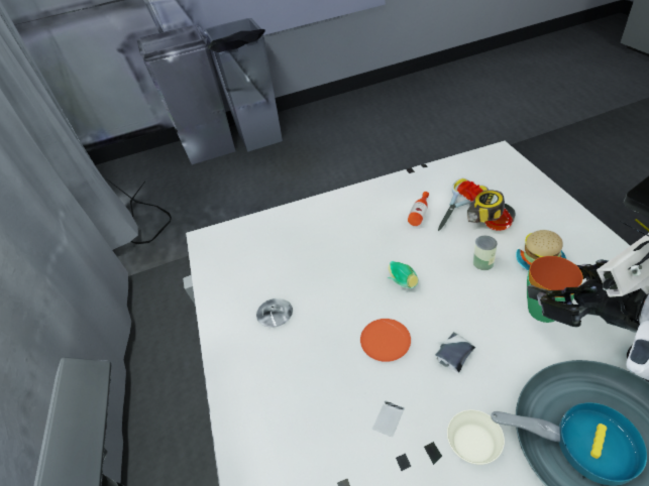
What depth does the camera see the green can near (x=483, y=256) at (cm)? Leave out the unit.
92

distance point (x=553, y=476) and point (x=321, y=219)
(in cm) Leave out the unit.
72

which is nearer, the pale yellow bowl near (x=479, y=437) or the red plate near (x=395, y=345)
pale yellow bowl

I want to know how far point (x=141, y=402) is from the camera. (in cm) Leave out the unit.
170

Is the green toy corn near (x=402, y=271) or is point (x=553, y=476) the farther one from the camera?
green toy corn near (x=402, y=271)

Compare the depth of the blue pan near (x=622, y=462) and the orange cup near (x=552, y=270). Which is farther?
orange cup

Could you estimate how far point (x=52, y=426) is from the camera (cm)? Leave out the unit.
36

Which is closer to the camera if you compare point (x=321, y=219) and point (x=290, y=444)?
point (x=290, y=444)

